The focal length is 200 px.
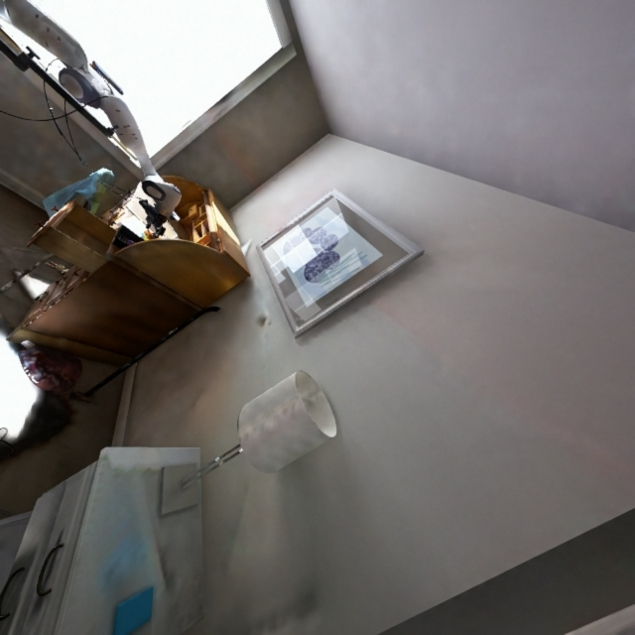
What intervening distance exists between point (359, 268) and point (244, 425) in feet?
2.82

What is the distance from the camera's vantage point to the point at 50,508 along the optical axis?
2.066 ft

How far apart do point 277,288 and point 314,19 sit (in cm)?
185.3

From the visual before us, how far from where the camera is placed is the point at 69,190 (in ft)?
3.86

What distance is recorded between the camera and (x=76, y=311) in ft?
3.74

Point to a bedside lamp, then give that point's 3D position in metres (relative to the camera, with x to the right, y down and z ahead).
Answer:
(291, 408), at (-0.078, 0.270, 0.605)

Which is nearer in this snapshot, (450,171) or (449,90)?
(449,90)

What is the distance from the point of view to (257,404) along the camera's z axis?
0.67m

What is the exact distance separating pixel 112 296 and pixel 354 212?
1.51 metres

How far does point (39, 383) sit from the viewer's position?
108.5cm

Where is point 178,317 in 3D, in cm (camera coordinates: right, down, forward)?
(-97.2, -0.3, 141.9)

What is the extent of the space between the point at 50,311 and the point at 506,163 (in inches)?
92.75

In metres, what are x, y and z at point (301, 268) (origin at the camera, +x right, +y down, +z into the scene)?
(-0.101, -0.304, 1.261)

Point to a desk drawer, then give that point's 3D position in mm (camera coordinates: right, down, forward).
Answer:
(84, 249), at (-1124, -328, 983)

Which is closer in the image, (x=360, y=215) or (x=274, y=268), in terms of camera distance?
(x=360, y=215)

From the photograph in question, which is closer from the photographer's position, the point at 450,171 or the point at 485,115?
the point at 485,115

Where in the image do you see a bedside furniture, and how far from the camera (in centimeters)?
[78, 483], 63.2 centimeters

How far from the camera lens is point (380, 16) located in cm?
98.9

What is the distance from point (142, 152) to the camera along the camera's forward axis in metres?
1.10

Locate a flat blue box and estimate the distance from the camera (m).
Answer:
[135,610], 0.517 m

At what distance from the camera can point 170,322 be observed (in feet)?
4.68
